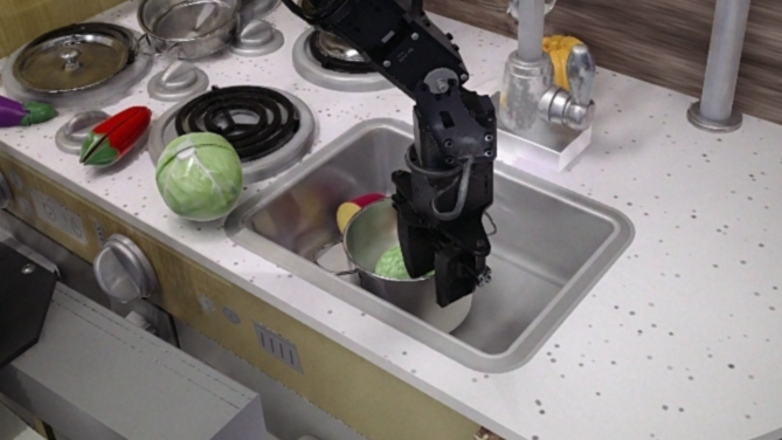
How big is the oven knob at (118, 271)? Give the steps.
Actual size ≈ 4.7 cm
Edge pixels: (103, 248), (136, 298)
Apparent size = √((136 - 103)² + (298 - 248)²) = 60 px
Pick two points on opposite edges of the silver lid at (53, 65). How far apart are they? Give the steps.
Actual size ≈ 9.7 cm
Edge pixels: (12, 74), (128, 51)
Apparent size = √((128 - 12)² + (74 - 51)²) = 118 px
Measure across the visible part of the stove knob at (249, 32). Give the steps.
Actual size ≈ 3.4 cm
Edge pixels: (236, 35), (270, 30)
Apparent size = √((270 - 236)² + (35 - 30)²) = 34 px
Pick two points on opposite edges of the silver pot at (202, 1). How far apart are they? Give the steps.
Actual size ≈ 9.7 cm
Edge pixels: (136, 11), (238, 11)
Apparent size = 238 - 136 = 102 px
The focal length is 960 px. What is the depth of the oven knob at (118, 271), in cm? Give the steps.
Depth = focal length · actual size / apparent size = 960 · 4.7 / 60 = 75.2 cm
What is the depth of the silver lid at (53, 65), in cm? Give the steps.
Depth = focal length · actual size / apparent size = 960 · 9.7 / 118 = 78.9 cm
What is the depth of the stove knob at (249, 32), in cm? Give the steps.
Depth = focal length · actual size / apparent size = 960 · 3.4 / 34 = 96.0 cm
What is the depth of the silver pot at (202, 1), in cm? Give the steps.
Depth = focal length · actual size / apparent size = 960 · 9.7 / 102 = 91.3 cm
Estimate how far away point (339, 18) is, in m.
0.50
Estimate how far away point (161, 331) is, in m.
0.78
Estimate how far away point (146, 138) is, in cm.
78.6
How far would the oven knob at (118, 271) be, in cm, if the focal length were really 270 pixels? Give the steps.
Depth = focal length · actual size / apparent size = 270 · 4.7 / 60 = 21.1 cm
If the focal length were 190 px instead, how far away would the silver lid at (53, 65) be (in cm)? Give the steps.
Depth = focal length · actual size / apparent size = 190 · 9.7 / 118 = 15.6 cm
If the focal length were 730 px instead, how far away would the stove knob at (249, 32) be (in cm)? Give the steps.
Depth = focal length · actual size / apparent size = 730 · 3.4 / 34 = 73.0 cm
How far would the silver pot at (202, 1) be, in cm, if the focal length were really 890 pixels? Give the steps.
Depth = focal length · actual size / apparent size = 890 · 9.7 / 102 = 84.6 cm
